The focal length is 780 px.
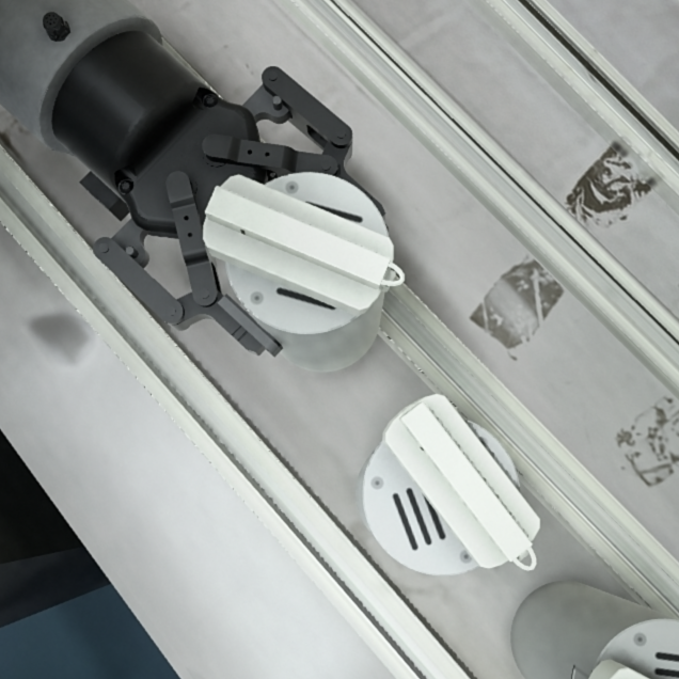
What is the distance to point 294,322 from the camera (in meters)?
0.351

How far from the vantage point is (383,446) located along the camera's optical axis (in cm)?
37.6

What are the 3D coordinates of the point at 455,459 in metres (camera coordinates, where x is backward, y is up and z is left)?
(-0.337, -0.052, -0.050)

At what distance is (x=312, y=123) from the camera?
0.406 m

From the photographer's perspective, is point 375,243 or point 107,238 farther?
point 107,238

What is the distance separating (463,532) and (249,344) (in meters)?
0.140

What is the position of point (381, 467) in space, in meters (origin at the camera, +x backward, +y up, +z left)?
(-0.374, -0.061, -0.020)

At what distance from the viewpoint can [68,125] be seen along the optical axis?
1.296 ft

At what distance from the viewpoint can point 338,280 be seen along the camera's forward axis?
32.9 cm

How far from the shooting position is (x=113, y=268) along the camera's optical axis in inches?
15.59

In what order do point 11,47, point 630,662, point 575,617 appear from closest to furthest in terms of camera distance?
point 630,662, point 11,47, point 575,617

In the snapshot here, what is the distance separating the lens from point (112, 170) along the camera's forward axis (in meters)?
0.395

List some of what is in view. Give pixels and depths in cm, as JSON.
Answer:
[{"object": "white light fixture", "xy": [426, 458], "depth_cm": 34.8}]

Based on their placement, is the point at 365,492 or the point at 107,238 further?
the point at 107,238

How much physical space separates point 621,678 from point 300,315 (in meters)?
0.208

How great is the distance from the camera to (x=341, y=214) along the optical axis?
14.08 inches

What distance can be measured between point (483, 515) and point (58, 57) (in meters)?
0.293

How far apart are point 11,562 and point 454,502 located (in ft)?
1.224
